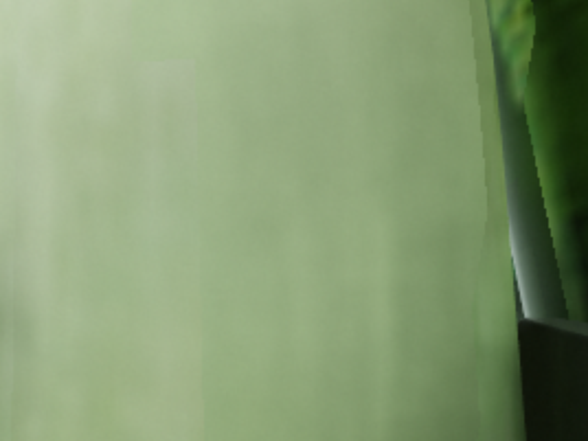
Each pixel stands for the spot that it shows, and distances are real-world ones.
The point at (356,356) and the point at (433,323) are 0.9 cm apart.
From where the picture was taken, the point at (242,93) is about 8.1 cm away.
The point at (356,356) lies at roughly 7.9 cm from the camera.
Straight-line distance, the point at (534,273) to the point at (279,295): 6.0 cm.
In camera coordinates, the point at (534,273) has a depth of 12.9 cm.
The Euclidean distance from the point at (242,93) to the point at (270,306) measures 1.8 cm.
The range from the camera to the point at (279,295) is 7.8 cm.
From the look of it, the point at (433,323) is 8.4 cm from the camera.
